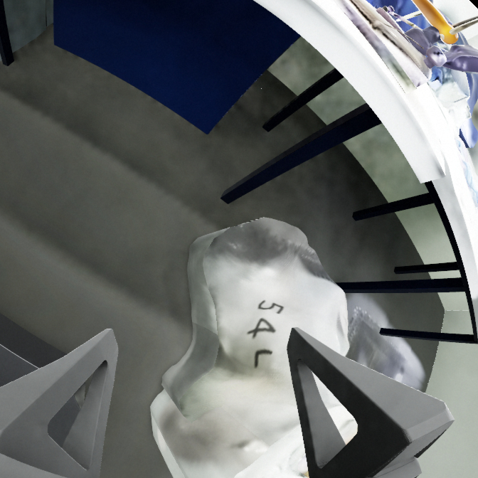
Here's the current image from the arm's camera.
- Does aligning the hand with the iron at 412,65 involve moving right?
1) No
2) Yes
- 2) Yes
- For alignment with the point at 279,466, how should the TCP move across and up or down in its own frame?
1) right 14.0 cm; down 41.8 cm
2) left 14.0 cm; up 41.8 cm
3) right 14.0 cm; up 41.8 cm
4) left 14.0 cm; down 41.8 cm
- 1) right 14.0 cm; down 41.8 cm
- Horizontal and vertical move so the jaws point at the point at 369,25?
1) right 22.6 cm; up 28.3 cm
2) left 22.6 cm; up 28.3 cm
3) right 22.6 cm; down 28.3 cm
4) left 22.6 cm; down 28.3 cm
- 1) right 22.6 cm; up 28.3 cm
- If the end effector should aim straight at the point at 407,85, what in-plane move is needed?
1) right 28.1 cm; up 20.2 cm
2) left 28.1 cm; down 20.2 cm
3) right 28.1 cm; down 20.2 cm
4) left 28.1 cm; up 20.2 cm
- 1) right 28.1 cm; up 20.2 cm
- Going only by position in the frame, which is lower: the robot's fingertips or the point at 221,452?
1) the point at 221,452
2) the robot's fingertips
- 1) the point at 221,452
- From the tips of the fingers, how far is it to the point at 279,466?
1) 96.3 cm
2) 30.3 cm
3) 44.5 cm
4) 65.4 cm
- 3) 44.5 cm
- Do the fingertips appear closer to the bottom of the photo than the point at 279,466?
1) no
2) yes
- 1) no
